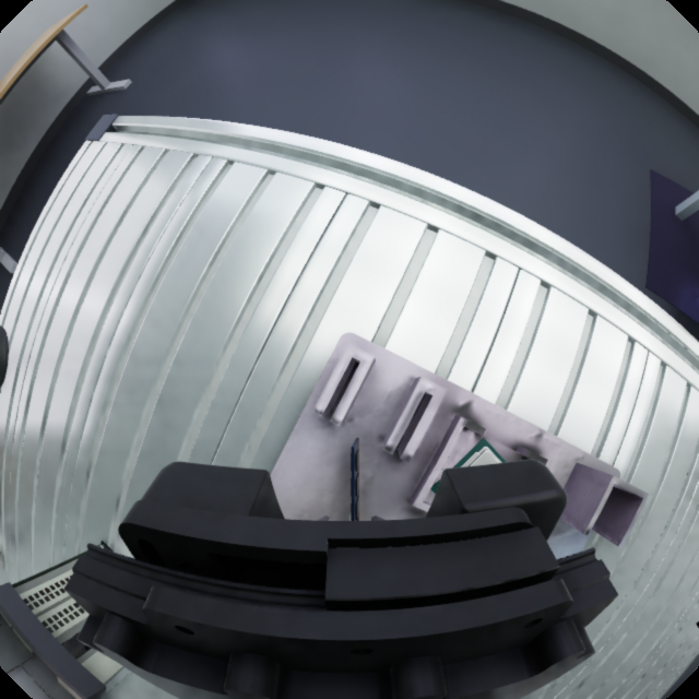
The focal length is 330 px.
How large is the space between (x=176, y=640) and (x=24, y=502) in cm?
39.8

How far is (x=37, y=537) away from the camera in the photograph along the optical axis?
192 millimetres

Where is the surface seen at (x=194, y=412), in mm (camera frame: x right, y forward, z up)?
(-98, 188, -40)

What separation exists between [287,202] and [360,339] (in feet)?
0.346

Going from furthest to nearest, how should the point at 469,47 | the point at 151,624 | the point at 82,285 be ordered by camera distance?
the point at 469,47 > the point at 82,285 > the point at 151,624

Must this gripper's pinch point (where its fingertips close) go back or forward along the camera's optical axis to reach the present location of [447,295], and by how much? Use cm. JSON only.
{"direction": "forward", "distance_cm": 3.7}

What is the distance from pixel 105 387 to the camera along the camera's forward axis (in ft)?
0.650

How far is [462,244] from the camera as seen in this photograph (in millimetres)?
184

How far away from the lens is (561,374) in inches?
6.64

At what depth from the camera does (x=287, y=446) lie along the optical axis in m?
0.175

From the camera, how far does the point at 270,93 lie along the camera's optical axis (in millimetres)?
1114

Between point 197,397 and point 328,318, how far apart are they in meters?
0.097

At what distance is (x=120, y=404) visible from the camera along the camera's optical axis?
7.67 inches

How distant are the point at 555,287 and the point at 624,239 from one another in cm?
123.2

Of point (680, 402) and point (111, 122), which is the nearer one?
point (680, 402)

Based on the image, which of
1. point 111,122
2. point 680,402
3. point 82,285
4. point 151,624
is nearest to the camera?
point 151,624

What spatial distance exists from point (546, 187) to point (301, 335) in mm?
1216

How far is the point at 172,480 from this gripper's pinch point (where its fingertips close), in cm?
12.3

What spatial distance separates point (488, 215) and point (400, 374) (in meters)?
0.119

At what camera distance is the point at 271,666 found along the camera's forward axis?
0.024m

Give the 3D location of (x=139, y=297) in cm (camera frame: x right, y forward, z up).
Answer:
(-15.5, 20.3, 3.8)

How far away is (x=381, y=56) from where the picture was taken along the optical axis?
109.2 cm

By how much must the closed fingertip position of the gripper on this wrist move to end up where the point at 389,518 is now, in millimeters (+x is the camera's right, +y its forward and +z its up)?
(22, 21, -10)

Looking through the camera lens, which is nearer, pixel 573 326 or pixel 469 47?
pixel 573 326

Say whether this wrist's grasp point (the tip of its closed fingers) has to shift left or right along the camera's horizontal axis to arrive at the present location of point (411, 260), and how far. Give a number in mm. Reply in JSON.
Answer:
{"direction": "right", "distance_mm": 36}

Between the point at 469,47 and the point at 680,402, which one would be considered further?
the point at 469,47

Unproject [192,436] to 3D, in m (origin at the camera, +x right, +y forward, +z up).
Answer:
(-0.103, 0.191, -0.057)
